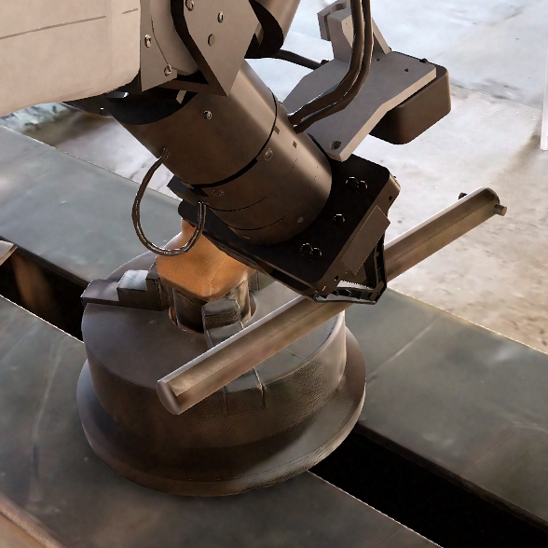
Prompt: I need the actual distance from the long metal bar located at x=288, y=319 to the spot at pixel x=288, y=279, not the on-screen one.
A: 0.8 in
B: 0.2 in
C: 1.6 in
D: 0.4 in
Response: C: 1.6 in

Prompt: What is the depth value of the long metal bar located at x=288, y=319?
A: 5.2 in
B: 10.7 in
C: 45.9 in
D: 22.1 in
Response: D: 22.1 in

Prompt: Of the spot at pixel x=191, y=369 and the spot at pixel x=326, y=467, which sits deeper in the scene?
A: the spot at pixel x=191, y=369
B: the spot at pixel x=326, y=467
Response: B: the spot at pixel x=326, y=467

Prompt: camera to the spot at pixel x=442, y=544 longer than camera to the spot at pixel x=274, y=331?
A: Yes
B: No
Response: A: Yes

Prompt: The spot at pixel x=199, y=338 — depth?
A: 28.6 in
B: 14.0 in
Response: A: 28.6 in

Prompt: What's the distance to the spot at pixel x=47, y=277 from the camera position?
A: 70.9 in
B: 44.6 in
C: 112.7 in
Response: B: 44.6 in

Prompt: What depth would a depth sensor at the camera report for the spot at pixel x=288, y=279?
A: 7.2 in
B: 20.8 in
C: 10.3 in
D: 14.6 in
Response: B: 20.8 in

